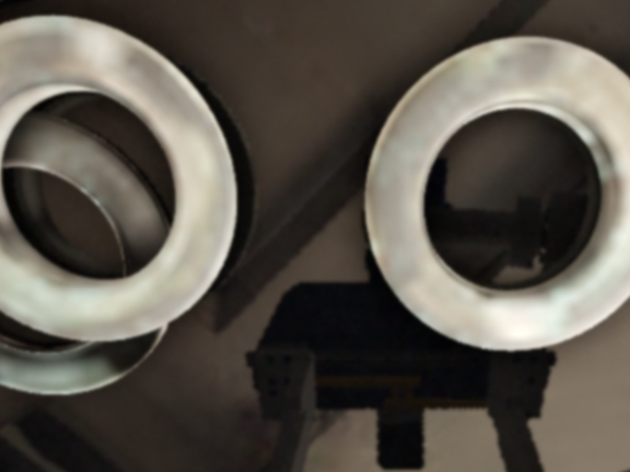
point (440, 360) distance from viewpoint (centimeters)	12.3
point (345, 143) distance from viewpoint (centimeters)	12.1
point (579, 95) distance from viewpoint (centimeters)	10.3
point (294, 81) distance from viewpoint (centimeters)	12.1
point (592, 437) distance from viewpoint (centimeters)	11.8
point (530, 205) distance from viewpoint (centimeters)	11.6
